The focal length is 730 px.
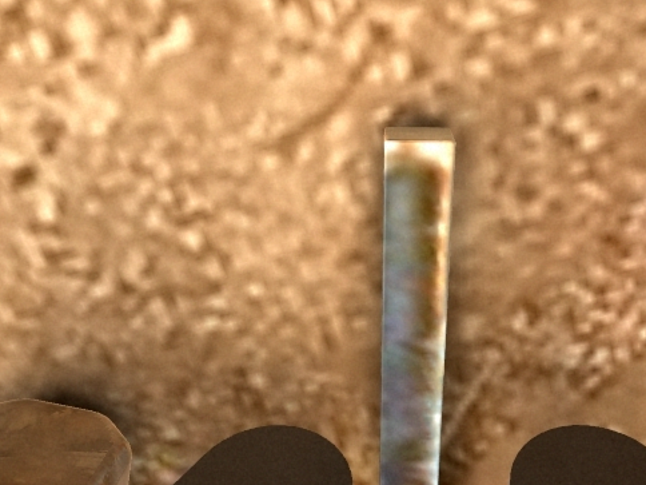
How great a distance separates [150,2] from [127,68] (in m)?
0.01

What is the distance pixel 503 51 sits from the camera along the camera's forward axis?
120 mm

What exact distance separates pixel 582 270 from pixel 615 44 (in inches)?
1.57

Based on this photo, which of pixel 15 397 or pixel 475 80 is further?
pixel 15 397

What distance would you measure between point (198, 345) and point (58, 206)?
0.117ft

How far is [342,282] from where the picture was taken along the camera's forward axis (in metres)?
0.14

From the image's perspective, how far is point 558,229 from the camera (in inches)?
5.10

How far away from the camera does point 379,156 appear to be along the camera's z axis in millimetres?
128

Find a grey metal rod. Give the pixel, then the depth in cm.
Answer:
[417,369], 12.8 cm

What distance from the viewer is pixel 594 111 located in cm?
12.2

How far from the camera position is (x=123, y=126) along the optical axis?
0.13 m

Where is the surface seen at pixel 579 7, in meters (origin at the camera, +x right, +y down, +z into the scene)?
(0.042, -0.038, 0.117)

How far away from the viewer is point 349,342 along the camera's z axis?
14.0 cm

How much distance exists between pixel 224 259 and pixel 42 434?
4.5 centimetres

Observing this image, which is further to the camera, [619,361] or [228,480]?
[619,361]

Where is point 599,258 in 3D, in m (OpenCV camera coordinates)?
(0.051, 0.003, 0.131)

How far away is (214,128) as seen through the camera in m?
0.13
